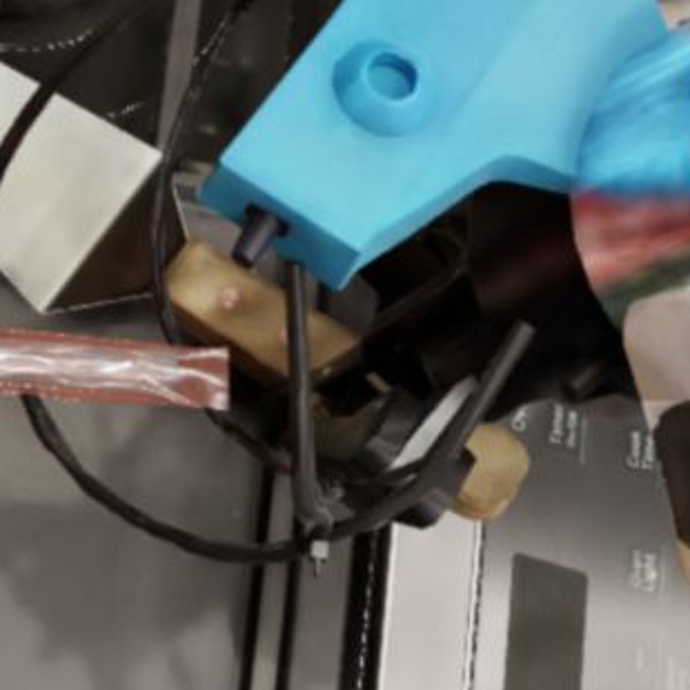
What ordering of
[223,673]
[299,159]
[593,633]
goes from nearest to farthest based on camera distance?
[299,159], [223,673], [593,633]

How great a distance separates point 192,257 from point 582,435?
0.451 ft

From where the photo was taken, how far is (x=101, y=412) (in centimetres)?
81.1

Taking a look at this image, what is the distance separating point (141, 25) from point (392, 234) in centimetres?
31.6

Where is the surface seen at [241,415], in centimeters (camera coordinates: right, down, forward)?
(-2.9, 2.0, 82.4)

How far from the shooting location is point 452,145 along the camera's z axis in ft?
2.06

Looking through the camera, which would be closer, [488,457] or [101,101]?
[488,457]

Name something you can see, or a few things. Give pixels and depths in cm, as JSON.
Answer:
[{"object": "translucent strip", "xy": [5, 359], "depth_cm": 71.1}]

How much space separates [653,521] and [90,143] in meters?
0.20

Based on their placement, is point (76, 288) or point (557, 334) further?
point (76, 288)

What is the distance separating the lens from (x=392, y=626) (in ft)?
2.70

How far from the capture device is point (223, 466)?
0.82 metres

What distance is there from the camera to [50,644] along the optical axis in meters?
0.78

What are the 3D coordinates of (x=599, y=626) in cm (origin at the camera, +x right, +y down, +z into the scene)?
(7.4, 8.2, 85.8)

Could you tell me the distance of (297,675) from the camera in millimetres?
787

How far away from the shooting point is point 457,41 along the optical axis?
63.5cm

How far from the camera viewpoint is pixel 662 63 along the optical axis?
0.63 metres

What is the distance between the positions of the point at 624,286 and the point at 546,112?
4.2cm
